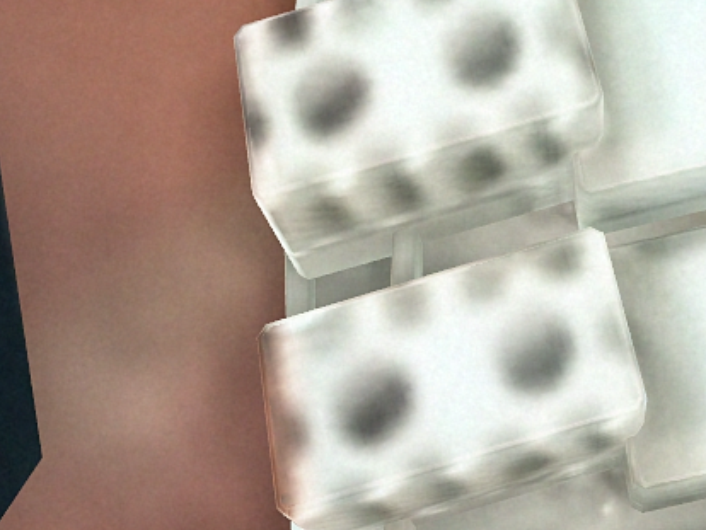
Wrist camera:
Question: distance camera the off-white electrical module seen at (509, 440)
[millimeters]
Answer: It's 93 millimeters away.

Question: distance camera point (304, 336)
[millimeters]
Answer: It's 97 millimeters away.

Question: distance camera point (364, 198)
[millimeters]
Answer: It's 104 millimeters away.

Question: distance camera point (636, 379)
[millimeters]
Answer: It's 93 millimeters away.

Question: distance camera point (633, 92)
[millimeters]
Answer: It's 106 millimeters away.

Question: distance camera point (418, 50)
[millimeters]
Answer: It's 102 millimeters away.

